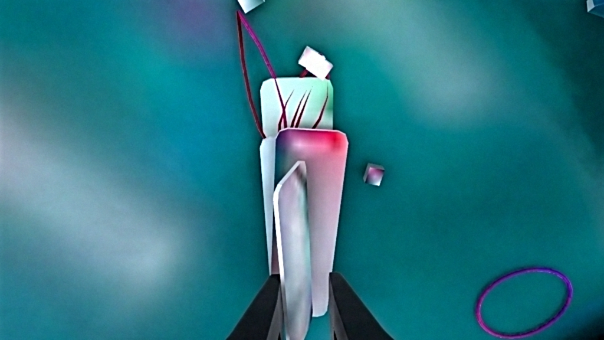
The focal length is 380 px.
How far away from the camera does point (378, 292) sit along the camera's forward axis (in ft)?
0.442

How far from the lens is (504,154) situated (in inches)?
4.41

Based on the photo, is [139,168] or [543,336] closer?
[139,168]

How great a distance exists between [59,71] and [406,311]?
5.26 inches

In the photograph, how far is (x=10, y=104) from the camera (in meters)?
0.102

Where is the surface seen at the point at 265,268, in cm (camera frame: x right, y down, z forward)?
(-1.2, 3.3, 12.9)

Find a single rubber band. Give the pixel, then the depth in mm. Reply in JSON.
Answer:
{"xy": [562, 311], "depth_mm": 139}

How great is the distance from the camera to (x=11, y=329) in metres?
0.138

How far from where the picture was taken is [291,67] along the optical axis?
0.326 feet

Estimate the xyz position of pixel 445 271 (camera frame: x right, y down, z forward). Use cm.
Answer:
(5.0, 3.5, 13.1)

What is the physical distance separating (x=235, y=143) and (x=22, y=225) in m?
0.073

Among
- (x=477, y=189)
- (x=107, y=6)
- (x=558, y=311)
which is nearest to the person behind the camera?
(x=107, y=6)

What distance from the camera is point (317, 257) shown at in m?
0.116

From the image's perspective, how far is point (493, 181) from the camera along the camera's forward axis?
0.381 feet

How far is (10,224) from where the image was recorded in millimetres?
118

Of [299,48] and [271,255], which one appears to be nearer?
[299,48]

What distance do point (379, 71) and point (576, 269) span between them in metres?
0.102

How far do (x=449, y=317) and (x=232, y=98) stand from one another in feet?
0.365
